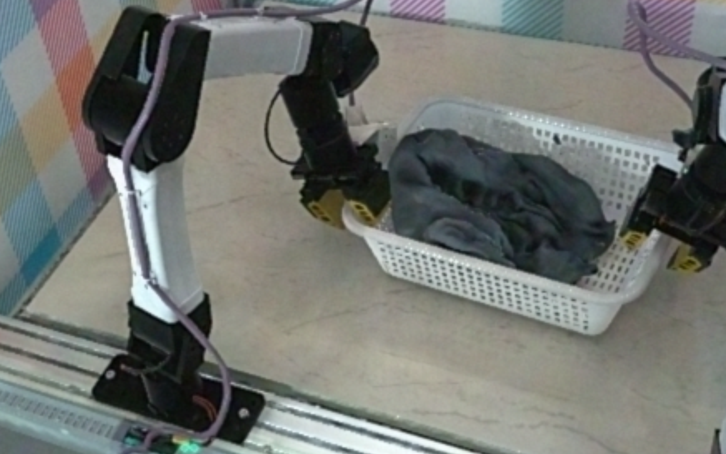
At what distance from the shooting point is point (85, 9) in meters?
1.563

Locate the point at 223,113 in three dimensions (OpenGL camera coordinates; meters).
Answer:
(-0.203, 0.162, -1.711)

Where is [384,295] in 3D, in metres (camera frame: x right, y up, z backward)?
(0.025, -0.083, -1.429)

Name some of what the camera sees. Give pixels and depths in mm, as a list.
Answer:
- white plastic basket [442, 117]: 1531 mm

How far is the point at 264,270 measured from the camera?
4.838 ft

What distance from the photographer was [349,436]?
128.0 cm

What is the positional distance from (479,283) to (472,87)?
41.8 centimetres

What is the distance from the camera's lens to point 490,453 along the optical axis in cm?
127.1

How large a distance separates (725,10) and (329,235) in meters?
0.617

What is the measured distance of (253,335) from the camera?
4.583ft

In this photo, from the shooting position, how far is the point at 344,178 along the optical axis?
4.461 ft

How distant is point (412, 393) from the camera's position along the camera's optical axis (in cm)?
131.7

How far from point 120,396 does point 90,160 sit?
1.444ft

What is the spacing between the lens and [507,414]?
128.7cm
